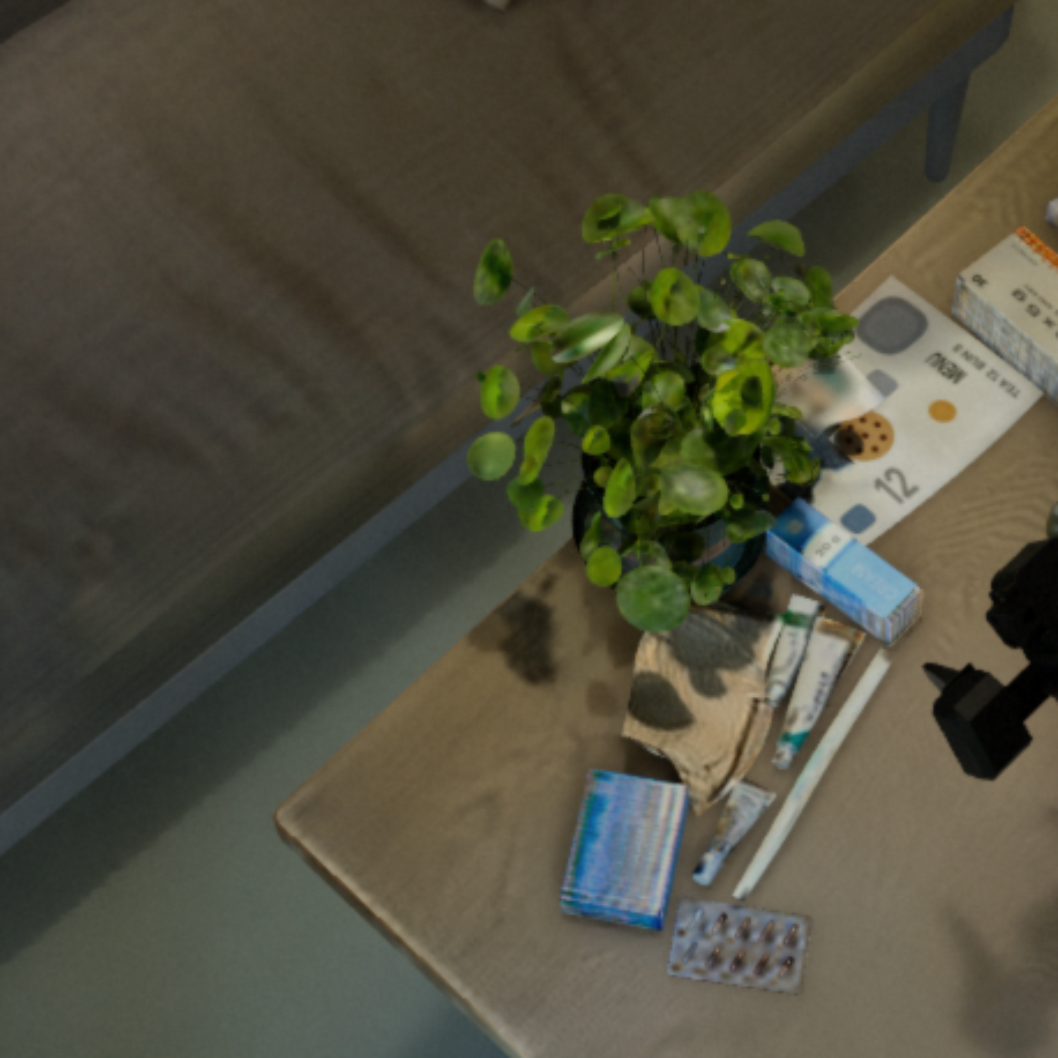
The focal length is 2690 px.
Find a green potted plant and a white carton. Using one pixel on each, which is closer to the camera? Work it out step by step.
Green potted plant: at (701, 456), depth ~ 189.7 cm
White carton: at (1017, 299), depth ~ 216.6 cm
Comparison: 189.7 < 216.6
Closer: green potted plant
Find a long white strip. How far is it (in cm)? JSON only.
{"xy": [848, 710], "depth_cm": 203.0}
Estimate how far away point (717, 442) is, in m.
1.886
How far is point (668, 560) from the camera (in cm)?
187.4
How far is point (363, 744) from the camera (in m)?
2.019
